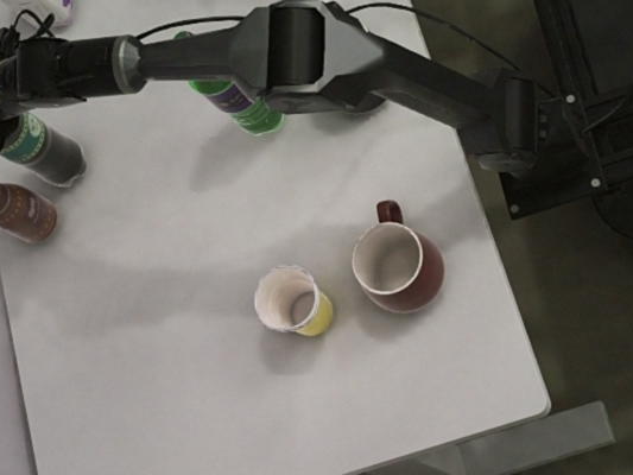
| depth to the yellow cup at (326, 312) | 1.73m |
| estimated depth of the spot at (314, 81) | 1.42m |
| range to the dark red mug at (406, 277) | 1.73m |
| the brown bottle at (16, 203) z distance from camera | 1.82m |
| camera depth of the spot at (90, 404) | 1.83m |
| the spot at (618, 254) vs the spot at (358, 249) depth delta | 0.80m |
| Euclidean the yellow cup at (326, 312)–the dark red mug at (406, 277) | 0.10m |
